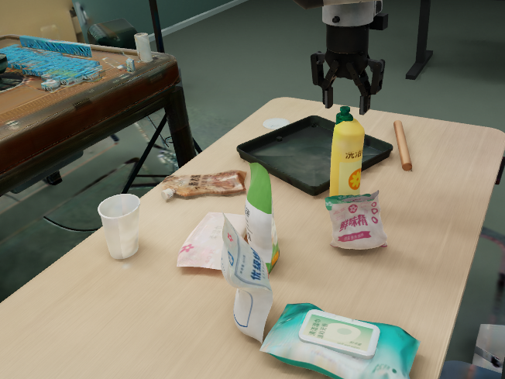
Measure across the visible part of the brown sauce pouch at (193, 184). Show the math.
Actual size ≈ 18.4 cm
Opposite edges: (162, 188), (243, 180)
Apparent size = √((243 - 162)² + (188 - 180)²) = 81 px
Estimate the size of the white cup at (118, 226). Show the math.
Actual size ≈ 12.0 cm
Opposite edges: (118, 194), (118, 258)
Apparent size = 258 - 194 = 64 px
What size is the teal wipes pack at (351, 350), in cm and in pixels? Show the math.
Actual size ≈ 20.3 cm
Opposite edges: (271, 329), (411, 366)
Apparent size = √((411 - 271)² + (366 - 329)²) = 145 px
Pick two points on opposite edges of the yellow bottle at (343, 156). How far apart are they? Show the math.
Actual size ≈ 5.8 cm
Opposite edges: (331, 156), (361, 158)
Apparent size = √((361 - 331)² + (158 - 156)²) = 30 px
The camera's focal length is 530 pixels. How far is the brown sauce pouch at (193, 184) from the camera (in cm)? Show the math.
Distance from the camera = focal length · actual size / apparent size = 530 · 18.4 / 81 = 120.4 cm
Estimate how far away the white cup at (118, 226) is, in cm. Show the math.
Distance from the camera = focal length · actual size / apparent size = 530 · 12.0 / 64 = 99.4 cm
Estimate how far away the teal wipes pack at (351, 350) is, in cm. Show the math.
Distance from the camera = focal length · actual size / apparent size = 530 · 20.3 / 145 = 74.2 cm
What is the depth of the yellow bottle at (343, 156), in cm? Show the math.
Distance from the camera = focal length · actual size / apparent size = 530 · 5.8 / 30 = 102.5 cm
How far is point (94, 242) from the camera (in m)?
1.040
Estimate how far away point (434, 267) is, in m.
0.937
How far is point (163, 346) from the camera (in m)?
0.802
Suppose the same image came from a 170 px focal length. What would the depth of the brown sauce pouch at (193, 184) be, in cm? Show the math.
Distance from the camera = focal length · actual size / apparent size = 170 · 18.4 / 81 = 38.6 cm
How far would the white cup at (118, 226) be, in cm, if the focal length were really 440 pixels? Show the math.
Distance from the camera = focal length · actual size / apparent size = 440 · 12.0 / 64 = 82.5 cm
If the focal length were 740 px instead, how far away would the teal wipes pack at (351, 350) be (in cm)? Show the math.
Distance from the camera = focal length · actual size / apparent size = 740 · 20.3 / 145 = 103.6 cm
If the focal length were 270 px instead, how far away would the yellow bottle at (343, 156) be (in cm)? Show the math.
Distance from the camera = focal length · actual size / apparent size = 270 · 5.8 / 30 = 52.2 cm
